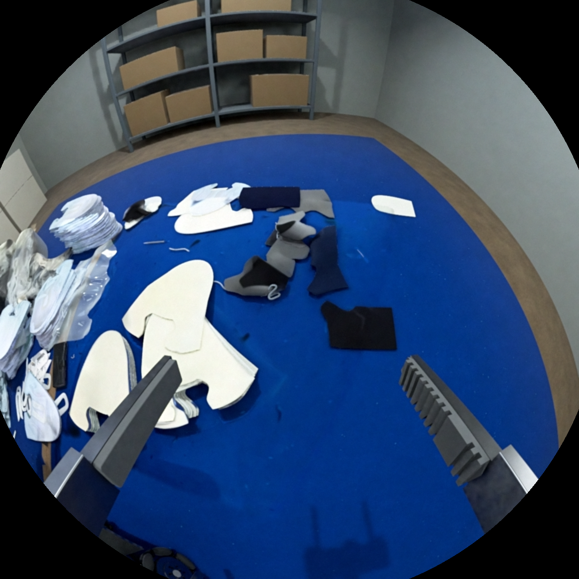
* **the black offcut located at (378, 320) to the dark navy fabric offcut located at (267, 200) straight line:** 62.8 cm
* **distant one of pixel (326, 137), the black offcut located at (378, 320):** Pixel (326, 137)
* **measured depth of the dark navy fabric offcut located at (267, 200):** 83.7 cm
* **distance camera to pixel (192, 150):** 122.4 cm
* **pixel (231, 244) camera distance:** 71.7 cm
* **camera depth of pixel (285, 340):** 54.7 cm
